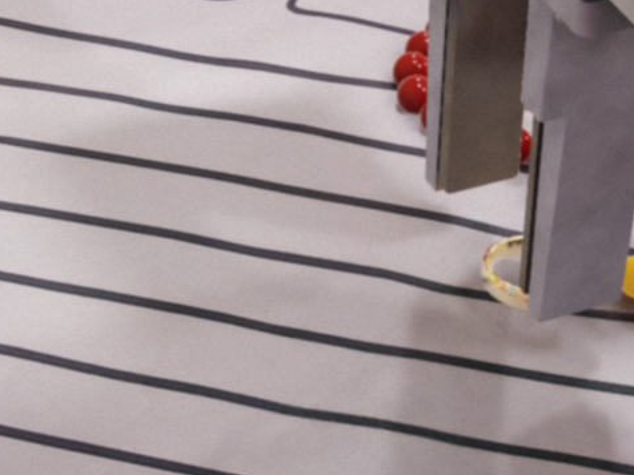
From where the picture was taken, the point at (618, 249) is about 44 centimetres away.
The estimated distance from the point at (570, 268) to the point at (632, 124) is 3 centimetres.
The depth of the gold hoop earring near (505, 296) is 47 centimetres.
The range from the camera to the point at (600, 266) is 45 centimetres.
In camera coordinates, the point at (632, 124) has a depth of 43 centimetres.
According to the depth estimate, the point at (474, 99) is 46 centimetres from the camera.
